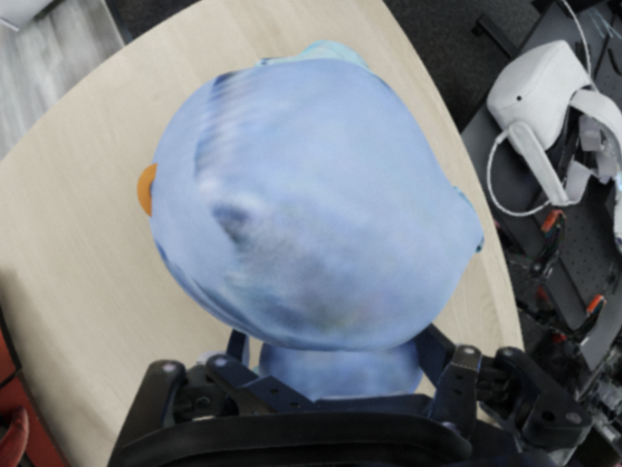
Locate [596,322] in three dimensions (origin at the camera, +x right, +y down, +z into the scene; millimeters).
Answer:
(471, 138, 354)

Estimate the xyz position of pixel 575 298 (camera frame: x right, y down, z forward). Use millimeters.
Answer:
(450, 104, 396)

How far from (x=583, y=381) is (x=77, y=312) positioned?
1.920m

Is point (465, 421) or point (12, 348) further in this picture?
point (12, 348)

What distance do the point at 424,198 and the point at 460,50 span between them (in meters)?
1.305

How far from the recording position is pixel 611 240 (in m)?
0.342

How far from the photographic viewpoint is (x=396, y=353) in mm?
138

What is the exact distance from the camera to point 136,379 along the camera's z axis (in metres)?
0.220

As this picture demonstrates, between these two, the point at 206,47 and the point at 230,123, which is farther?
the point at 206,47

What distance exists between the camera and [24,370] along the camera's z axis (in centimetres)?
20.8

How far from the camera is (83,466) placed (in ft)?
0.759

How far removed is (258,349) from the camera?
22.5 centimetres

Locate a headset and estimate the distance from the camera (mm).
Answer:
[538,74], 244 mm

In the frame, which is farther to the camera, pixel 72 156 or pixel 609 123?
pixel 609 123

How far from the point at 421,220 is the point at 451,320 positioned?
16.8 cm

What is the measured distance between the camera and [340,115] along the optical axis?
0.100 meters

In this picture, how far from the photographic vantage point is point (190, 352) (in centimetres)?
22.1

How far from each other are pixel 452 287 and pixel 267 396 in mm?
95
